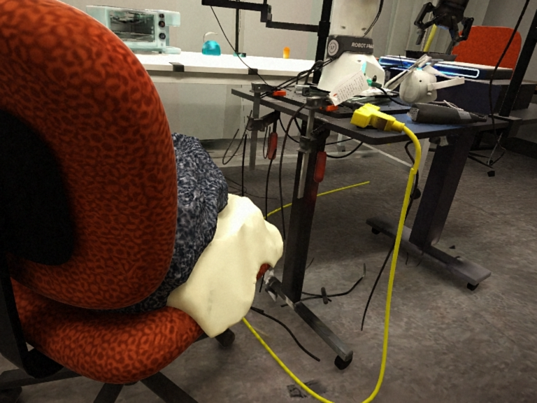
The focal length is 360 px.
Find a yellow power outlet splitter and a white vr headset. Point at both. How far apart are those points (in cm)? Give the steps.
Yellow power outlet splitter: at (373, 119), depth ≈ 77.3 cm
White vr headset: at (412, 88), depth ≈ 104.7 cm
Offset in the image plane ≈ 24.8 cm
Depth offset = 104.7 - 77.3 = 27.4 cm
Straight-line distance = sqrt(offset in the image plane^2 + depth offset^2) = sqrt(24.8^2 + 27.4^2) = 37.0 cm
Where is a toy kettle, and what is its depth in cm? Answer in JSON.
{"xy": [209, 49], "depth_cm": 215.6}
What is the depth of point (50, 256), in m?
0.491
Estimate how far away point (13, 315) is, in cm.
52.8
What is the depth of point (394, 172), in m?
2.916
